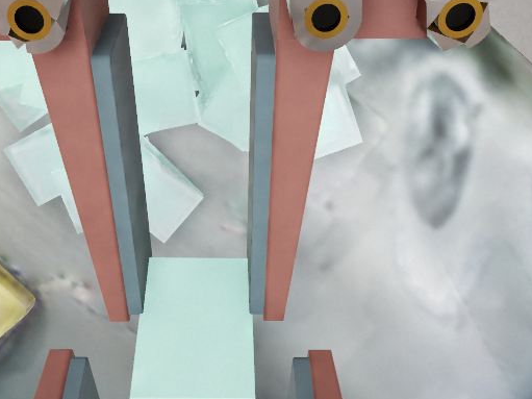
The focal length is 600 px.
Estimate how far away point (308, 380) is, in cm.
11.0
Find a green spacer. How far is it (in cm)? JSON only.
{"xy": [197, 340], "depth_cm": 12.3}
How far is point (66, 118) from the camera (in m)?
0.10
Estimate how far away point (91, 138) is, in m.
0.10
